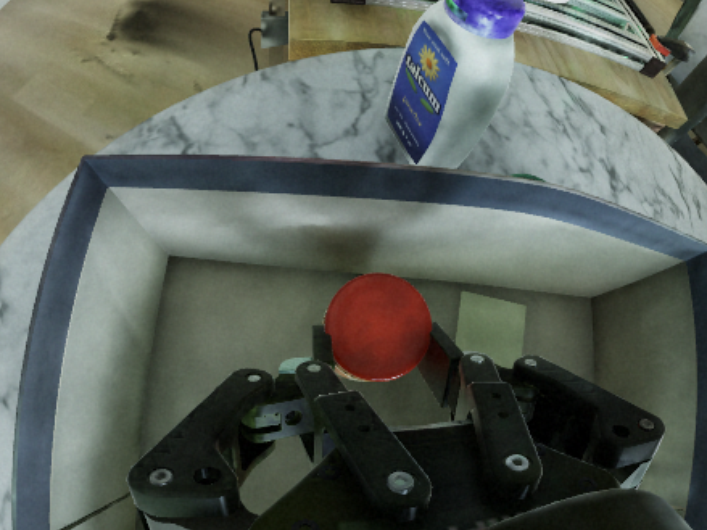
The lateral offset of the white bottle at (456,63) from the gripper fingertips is 4 centimetres right.
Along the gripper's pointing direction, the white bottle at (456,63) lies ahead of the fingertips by 3 centimetres.
